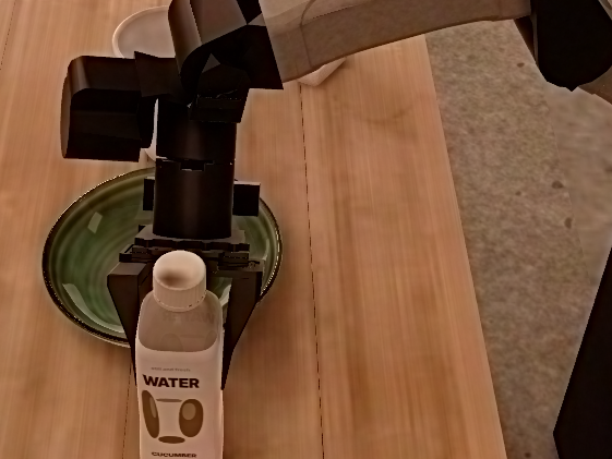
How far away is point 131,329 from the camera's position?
0.806 m

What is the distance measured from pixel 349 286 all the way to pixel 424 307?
7.0 centimetres

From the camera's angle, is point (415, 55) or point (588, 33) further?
point (415, 55)

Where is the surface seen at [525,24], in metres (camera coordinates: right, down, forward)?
(0.158, -0.148, 0.817)

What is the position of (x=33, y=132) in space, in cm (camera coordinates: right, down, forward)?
(-26.8, -9.6, 115.5)

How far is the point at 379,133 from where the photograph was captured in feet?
3.826

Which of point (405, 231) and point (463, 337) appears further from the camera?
point (405, 231)

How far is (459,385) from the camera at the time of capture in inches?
37.74

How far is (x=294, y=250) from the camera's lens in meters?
1.057

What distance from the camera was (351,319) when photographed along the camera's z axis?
1.004 metres

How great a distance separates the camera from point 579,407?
1.325 m

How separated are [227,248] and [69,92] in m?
0.151

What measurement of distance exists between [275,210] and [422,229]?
0.140 metres

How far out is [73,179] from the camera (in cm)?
111.3

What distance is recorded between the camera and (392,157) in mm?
1143

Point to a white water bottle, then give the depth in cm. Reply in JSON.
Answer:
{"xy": [172, 419], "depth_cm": 80.8}

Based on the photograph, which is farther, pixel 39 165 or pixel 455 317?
pixel 39 165

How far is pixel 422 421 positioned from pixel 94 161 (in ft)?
1.375
